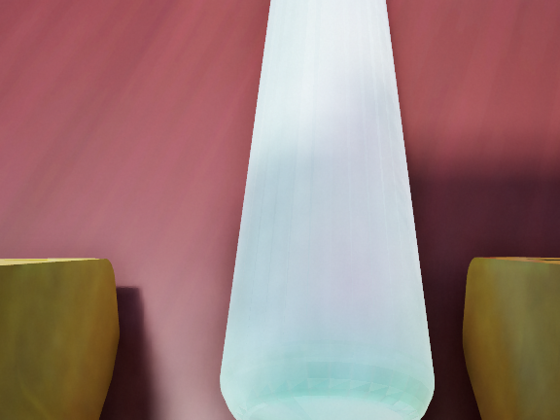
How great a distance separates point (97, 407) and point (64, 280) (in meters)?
0.02

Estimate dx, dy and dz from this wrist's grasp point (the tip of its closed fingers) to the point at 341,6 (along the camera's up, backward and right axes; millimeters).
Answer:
(40, -1, 7)

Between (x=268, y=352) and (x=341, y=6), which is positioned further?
(x=341, y=6)

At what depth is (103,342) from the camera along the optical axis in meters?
0.09

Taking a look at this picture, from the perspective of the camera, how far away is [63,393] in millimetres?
73

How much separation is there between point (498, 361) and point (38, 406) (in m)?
0.05

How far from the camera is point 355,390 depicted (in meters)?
0.06

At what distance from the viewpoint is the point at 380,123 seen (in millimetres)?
81

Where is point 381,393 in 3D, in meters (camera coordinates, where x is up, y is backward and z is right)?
(-0.017, -0.063, 0.010)

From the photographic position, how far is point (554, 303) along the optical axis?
0.199 feet

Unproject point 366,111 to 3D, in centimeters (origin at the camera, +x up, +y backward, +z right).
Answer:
(1.2, -8.1, 1.0)

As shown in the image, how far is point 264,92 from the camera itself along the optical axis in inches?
3.46

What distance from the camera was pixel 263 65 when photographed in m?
0.09

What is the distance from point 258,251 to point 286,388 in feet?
0.05

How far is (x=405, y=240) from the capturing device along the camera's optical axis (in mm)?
74

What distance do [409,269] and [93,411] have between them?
43 millimetres

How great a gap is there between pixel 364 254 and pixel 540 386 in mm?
21

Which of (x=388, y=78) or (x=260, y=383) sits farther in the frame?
(x=388, y=78)

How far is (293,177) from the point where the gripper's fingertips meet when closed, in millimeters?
22

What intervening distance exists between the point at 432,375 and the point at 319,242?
1.8 cm

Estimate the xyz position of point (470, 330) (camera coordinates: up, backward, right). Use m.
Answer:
(-0.016, -0.087, 0.025)

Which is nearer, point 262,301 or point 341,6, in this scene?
point 262,301

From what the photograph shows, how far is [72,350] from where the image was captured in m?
0.08

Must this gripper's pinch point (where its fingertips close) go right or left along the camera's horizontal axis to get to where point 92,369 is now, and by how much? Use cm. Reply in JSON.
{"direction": "left", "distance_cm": 2.4}
